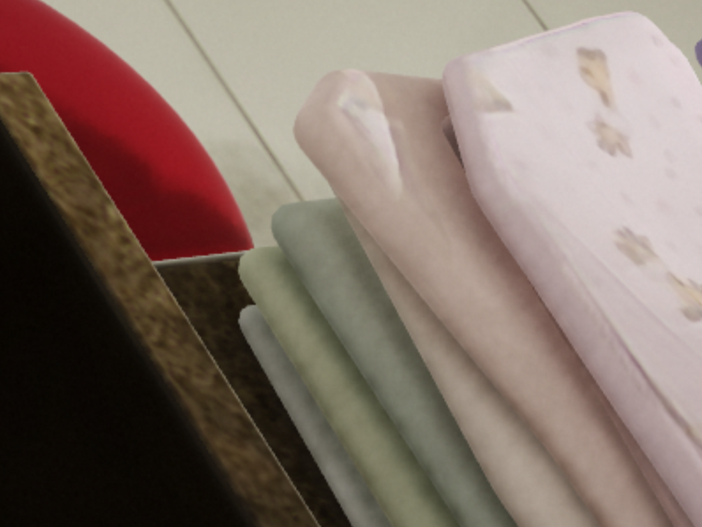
Q: depth from camera for point (327, 423)
A: 103.6 cm
Q: Quick one: point (52, 20) or point (485, 252), which is farther out from the camera?
A: Point (52, 20)
Q: What's the z-distance of point (272, 363) from the camera?
A: 105.1 cm
Q: the depth at point (418, 406)?
A: 99.6 cm
Q: For the log: distance between point (544, 492) and point (418, 406)?
A: 5.6 cm
Q: Please report the distance between the lens and point (170, 476).
A: 86.6 cm
Q: Where along the depth axis is point (544, 492), counting from the camera?
A: 96.3 cm
